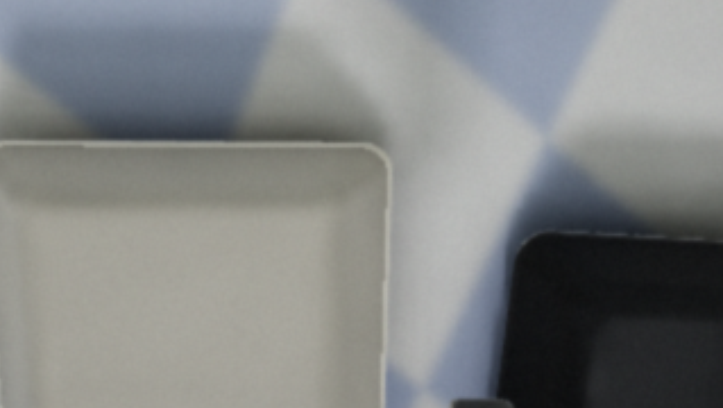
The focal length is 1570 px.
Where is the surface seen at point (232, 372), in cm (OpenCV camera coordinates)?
(-1.4, 1.8, 16.5)

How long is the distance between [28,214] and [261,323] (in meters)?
0.026

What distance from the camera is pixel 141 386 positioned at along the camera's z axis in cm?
16.5

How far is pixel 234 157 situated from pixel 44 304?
0.98 inches

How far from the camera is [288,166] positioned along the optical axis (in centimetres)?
16.2

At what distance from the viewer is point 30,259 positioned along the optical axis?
160 mm

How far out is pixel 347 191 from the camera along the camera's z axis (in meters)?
0.161

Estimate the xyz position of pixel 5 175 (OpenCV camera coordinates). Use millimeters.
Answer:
(-37, -3, 161)

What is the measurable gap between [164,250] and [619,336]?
0.048m

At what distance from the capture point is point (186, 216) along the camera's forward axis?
15.8cm

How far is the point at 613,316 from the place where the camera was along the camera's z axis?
164mm

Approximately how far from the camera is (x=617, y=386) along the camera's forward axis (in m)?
0.167

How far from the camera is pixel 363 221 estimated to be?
6.49 inches

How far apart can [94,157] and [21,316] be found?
0.019m

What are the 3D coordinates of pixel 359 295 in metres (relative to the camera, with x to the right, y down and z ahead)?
(0.000, 0.010, 0.168)

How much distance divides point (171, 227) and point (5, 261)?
20 mm

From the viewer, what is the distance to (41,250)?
15.9cm
